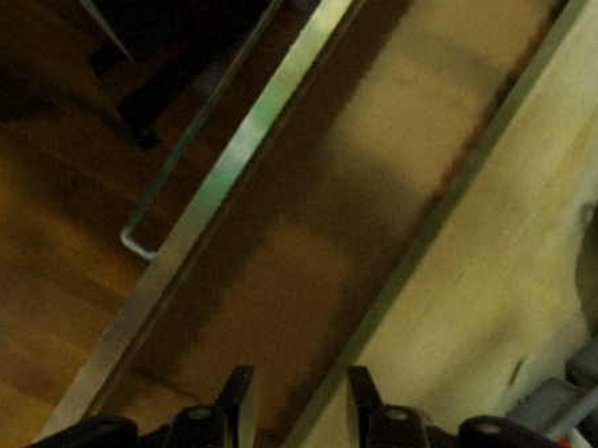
Please identify which of the spot at x=333, y=332 and the spot at x=240, y=162 is nearest the camera.
The spot at x=240, y=162.
Please identify which of the spot at x=125, y=102 and the spot at x=249, y=215 is nearest the camera.
The spot at x=249, y=215.
Depth reading at the spot at x=253, y=187?
458 mm.
i need the depth for the spot at x=356, y=256
488 mm.
What's the distance from my viewpoint to the spot at x=260, y=222?
463 mm.
What's the straight distance from the spot at x=333, y=332 over to the spot at x=253, y=187?
196 mm.
